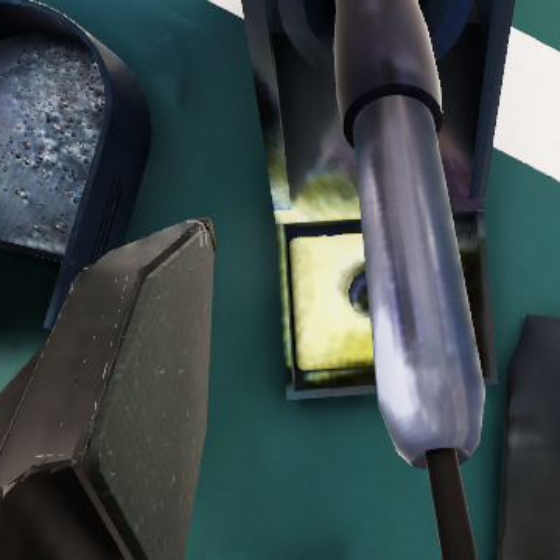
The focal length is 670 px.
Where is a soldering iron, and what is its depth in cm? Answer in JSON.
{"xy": [388, 119], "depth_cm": 12.2}
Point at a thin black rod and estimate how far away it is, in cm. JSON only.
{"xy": [459, 532], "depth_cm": 8.2}
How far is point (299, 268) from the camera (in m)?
0.243
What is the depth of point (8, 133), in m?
0.250
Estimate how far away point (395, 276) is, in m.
0.102
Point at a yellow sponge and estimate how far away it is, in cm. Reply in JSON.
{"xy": [325, 315], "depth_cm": 24.2}
